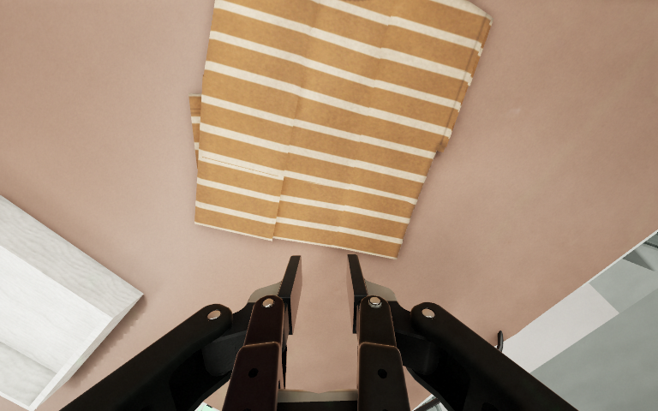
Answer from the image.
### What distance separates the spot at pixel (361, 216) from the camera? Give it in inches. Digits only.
9.7

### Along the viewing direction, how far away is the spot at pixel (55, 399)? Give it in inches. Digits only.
13.9

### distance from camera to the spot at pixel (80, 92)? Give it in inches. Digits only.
8.8

